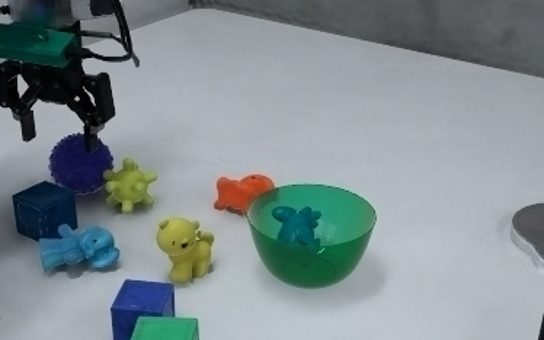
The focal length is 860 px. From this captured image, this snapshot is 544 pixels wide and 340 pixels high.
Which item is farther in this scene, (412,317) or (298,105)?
(298,105)

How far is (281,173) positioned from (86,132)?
310mm

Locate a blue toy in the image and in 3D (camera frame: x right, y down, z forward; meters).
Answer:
[54, 255], at (-0.255, 0.100, 1.031)

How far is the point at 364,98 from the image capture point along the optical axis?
1.572m

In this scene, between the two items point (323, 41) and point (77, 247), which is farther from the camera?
point (323, 41)

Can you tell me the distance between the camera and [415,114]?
59.31 inches

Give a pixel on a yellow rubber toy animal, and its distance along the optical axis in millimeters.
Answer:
(191,262), 1016 millimeters

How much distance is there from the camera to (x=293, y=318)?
0.956m

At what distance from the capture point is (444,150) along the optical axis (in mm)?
1369

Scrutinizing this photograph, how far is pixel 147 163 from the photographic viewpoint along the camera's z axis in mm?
1313

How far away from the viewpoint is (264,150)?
4.464ft

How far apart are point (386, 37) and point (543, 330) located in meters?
1.360

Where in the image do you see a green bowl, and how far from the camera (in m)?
[326,260], 0.950 m

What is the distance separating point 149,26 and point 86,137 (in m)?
0.879

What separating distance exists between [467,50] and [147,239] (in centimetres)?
91.9

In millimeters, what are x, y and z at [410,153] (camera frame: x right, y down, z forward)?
(220, -27, 1358)

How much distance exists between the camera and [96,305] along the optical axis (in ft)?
3.210

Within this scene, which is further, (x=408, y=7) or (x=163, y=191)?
(x=408, y=7)

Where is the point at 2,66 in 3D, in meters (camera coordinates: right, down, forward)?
(-0.333, -0.128, 1.102)

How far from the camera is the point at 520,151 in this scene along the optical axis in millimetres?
1368
